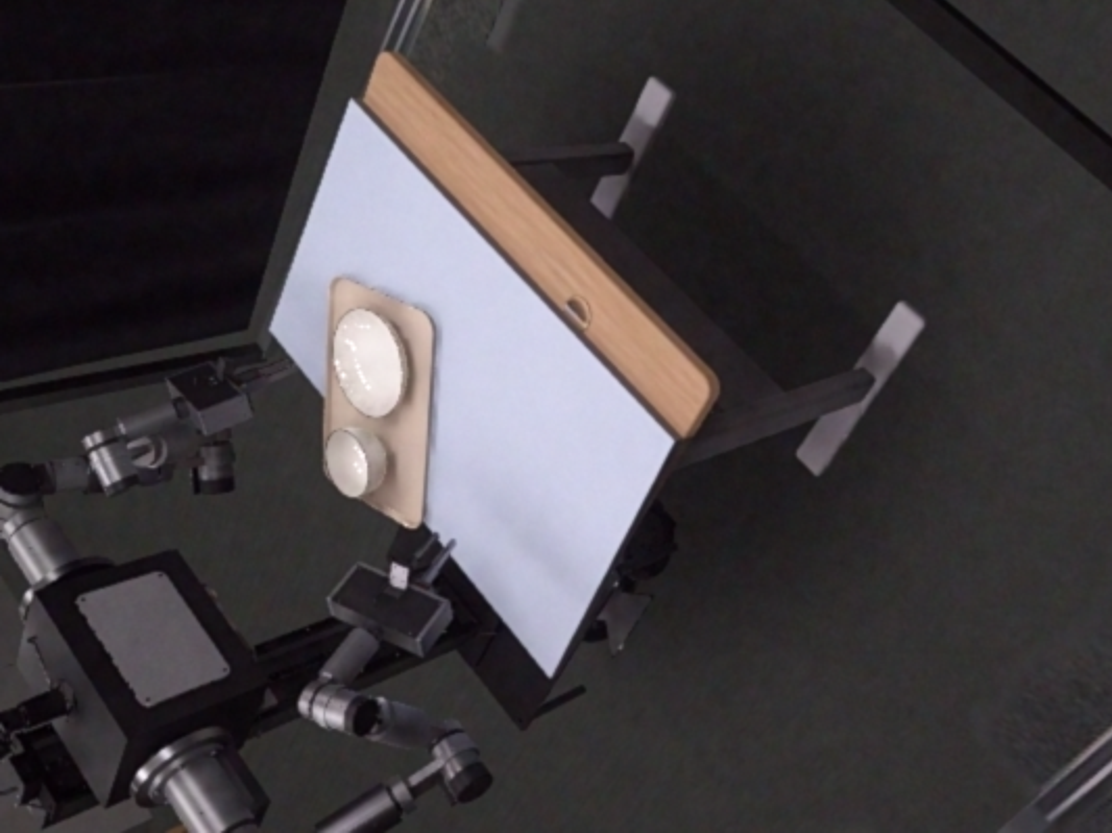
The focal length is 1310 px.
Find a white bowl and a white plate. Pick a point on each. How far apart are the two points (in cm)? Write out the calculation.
White bowl: pixel (349, 449), depth ≈ 220.5 cm
White plate: pixel (370, 353), depth ≈ 213.9 cm
Difference across the image ≈ 16.6 cm
Depth difference = 220.5 - 213.9 = 6.6 cm
Total distance = √(difference across the image² + depth difference²) = √(16.6² + 6.6²) = 17.9 cm
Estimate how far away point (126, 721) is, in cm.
183.6
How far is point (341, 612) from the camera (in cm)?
189.6
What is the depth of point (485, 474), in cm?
203.0
